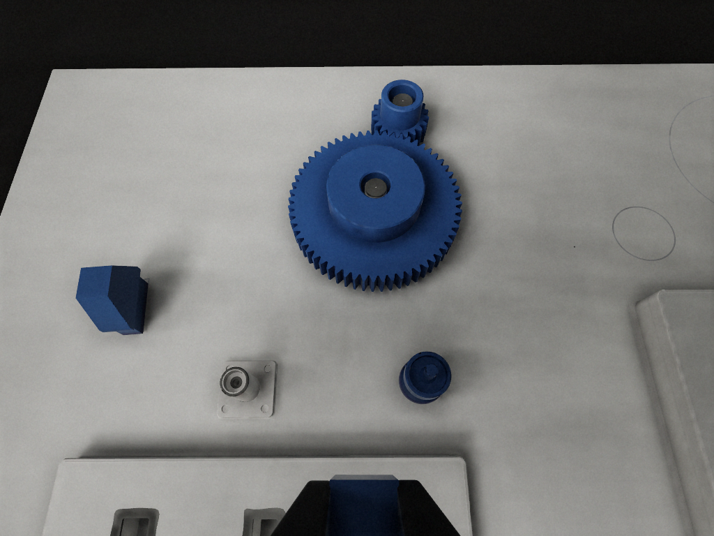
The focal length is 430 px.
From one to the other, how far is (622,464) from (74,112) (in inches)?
9.56

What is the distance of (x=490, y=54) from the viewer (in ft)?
0.675

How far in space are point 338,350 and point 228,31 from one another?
0.556ft

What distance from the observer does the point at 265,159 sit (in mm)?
175

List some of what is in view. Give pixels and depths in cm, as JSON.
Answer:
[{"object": "small blue round connector", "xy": [430, 374], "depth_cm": 12.0}, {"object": "blue angular block", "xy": [107, 292], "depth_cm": 12.6}]

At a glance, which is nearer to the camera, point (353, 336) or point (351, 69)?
point (353, 336)

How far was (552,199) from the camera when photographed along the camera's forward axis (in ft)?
0.547

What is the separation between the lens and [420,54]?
0.206 m

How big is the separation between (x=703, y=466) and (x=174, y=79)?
23.5 cm

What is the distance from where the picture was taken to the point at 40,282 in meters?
0.155

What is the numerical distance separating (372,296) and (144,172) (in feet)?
0.342

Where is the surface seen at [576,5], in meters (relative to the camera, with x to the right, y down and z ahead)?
(0.110, -0.132, 0.218)

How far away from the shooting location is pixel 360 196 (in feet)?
0.473

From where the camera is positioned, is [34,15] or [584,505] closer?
[584,505]

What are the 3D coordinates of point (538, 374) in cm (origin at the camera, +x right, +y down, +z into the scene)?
(5.9, 3.5, 14.1)

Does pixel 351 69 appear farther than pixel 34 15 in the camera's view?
No

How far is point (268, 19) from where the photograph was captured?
216 mm

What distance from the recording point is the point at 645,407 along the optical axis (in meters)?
0.137
